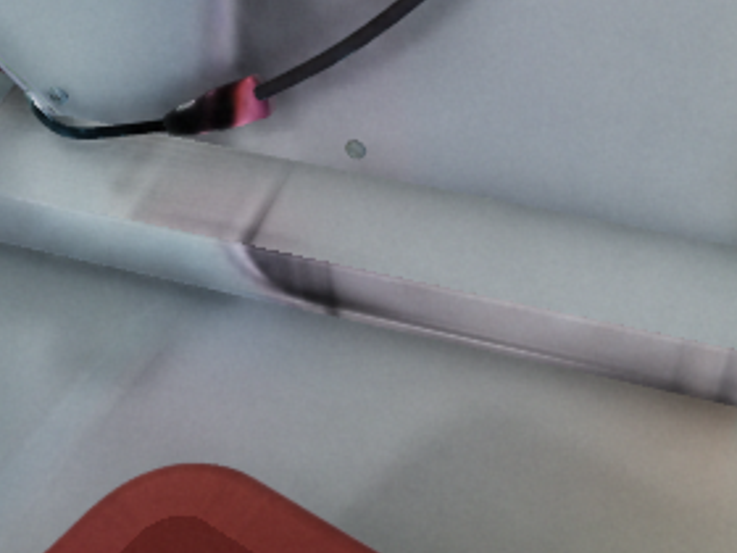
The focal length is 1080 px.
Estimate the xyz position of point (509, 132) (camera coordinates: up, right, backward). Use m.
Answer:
(0.034, 0.034, -0.262)

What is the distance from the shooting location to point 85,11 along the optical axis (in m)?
0.286

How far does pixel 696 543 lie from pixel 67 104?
0.672 ft

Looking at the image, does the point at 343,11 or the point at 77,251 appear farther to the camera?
the point at 77,251

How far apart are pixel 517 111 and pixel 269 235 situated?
0.226 ft

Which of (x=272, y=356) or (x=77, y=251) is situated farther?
(x=77, y=251)

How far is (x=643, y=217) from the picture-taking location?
26.4 cm

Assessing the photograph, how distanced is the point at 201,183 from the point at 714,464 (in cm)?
15.0

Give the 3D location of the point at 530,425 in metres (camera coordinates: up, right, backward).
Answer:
(-0.035, 0.038, -0.252)

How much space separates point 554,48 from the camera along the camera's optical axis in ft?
0.790

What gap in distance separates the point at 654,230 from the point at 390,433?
0.272 feet

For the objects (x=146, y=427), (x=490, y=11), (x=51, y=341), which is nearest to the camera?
(x=490, y=11)

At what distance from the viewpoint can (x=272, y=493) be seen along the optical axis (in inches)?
6.74

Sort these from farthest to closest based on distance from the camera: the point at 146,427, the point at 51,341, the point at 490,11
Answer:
the point at 51,341
the point at 146,427
the point at 490,11

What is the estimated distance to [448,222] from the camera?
0.901 ft

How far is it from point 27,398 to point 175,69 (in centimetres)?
9.1

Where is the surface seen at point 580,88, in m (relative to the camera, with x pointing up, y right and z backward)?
(0.043, 0.048, -0.245)

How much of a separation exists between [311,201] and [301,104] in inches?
0.96

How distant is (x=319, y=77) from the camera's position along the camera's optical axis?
0.272m

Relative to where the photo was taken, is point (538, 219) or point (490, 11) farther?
point (538, 219)

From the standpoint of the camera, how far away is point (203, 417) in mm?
263

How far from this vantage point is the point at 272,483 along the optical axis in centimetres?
24.7

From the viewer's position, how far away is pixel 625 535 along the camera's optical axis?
9.02 inches
